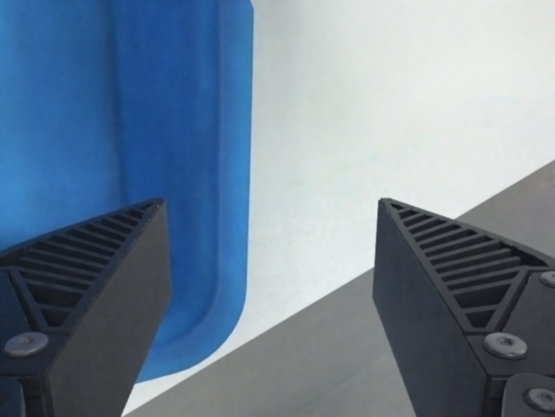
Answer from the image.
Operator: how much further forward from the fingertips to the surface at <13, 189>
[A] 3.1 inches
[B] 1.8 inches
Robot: [A] 3.1 inches
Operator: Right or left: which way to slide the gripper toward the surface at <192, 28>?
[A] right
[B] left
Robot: [B] left
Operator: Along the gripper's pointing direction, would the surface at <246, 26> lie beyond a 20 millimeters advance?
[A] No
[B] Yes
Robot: [B] Yes
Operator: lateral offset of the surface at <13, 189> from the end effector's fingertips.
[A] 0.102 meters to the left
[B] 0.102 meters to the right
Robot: [A] 0.102 meters to the left
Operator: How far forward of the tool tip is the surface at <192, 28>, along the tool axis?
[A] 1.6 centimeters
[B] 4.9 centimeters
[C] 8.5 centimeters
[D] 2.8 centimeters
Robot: [B] 4.9 centimeters
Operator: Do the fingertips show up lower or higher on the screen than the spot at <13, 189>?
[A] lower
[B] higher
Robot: [A] lower
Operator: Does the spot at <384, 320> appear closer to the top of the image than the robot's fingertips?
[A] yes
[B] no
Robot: [B] no
